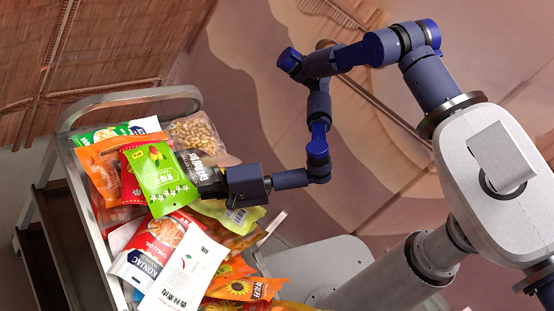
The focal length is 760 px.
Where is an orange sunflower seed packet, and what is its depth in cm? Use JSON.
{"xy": [257, 292], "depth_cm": 180.4}
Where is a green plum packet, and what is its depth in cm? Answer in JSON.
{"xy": [161, 180], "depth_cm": 182.3}
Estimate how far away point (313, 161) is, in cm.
176.4
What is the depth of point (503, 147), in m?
1.30
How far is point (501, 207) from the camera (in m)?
1.48
